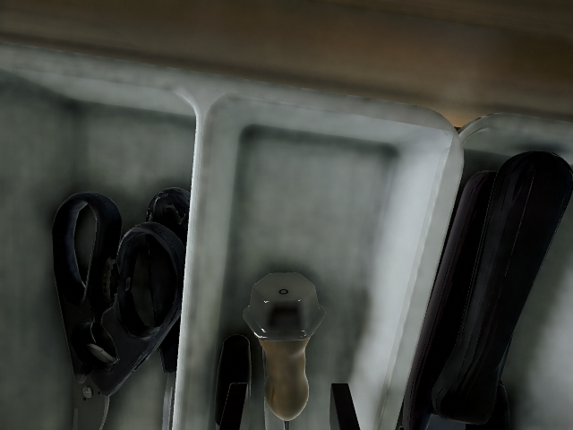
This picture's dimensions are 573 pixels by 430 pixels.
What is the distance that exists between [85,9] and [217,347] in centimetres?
16.3

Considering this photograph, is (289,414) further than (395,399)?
Yes

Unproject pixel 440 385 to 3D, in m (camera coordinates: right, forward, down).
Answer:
(0.081, 0.141, 0.090)

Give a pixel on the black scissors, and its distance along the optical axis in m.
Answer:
(106, 370), 0.148 m

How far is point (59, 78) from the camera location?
104 mm

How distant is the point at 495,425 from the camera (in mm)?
152

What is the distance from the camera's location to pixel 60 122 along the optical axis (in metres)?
0.137

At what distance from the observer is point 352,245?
155 mm

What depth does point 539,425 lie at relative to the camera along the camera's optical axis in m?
0.141

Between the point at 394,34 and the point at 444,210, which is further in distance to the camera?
the point at 444,210

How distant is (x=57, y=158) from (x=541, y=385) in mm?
283

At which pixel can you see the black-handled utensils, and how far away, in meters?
[483, 331], 0.128 meters

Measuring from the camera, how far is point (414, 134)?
4.53 inches

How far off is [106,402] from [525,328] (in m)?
0.249

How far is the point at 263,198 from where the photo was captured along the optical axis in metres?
0.150

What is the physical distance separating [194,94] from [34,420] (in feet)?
0.655

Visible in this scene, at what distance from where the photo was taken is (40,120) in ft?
0.419

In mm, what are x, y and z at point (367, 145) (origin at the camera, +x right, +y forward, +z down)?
(43, 142, -37)
